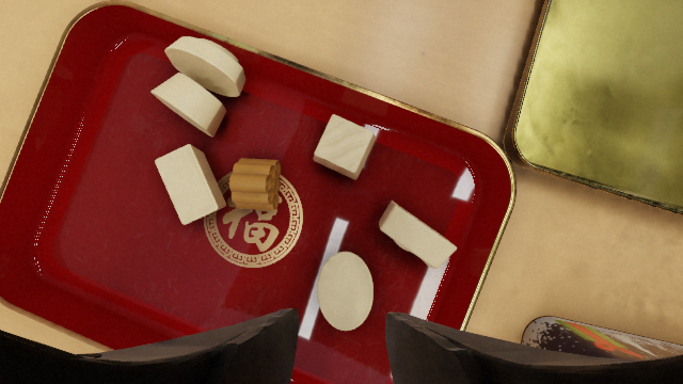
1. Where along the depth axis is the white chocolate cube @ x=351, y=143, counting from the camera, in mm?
roughly 134 millimetres
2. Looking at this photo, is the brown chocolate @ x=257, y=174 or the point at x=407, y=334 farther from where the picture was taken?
the brown chocolate @ x=257, y=174
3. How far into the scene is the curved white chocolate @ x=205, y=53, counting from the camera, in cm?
roughly 12.7 centimetres
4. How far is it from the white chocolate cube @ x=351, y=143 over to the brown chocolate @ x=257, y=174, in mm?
roughly 49 millimetres
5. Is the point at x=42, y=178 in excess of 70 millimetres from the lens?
yep
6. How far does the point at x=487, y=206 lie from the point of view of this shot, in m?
roughly 0.139 metres
